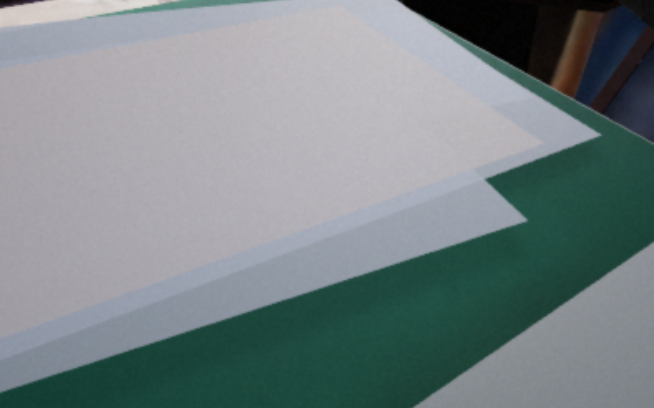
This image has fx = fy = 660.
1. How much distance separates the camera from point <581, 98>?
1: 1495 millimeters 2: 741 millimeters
1: 1495 millimeters
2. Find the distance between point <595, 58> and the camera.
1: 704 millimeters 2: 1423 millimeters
2: 1423 millimeters
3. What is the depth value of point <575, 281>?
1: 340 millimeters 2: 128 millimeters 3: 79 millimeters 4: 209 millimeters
2: 128 millimeters
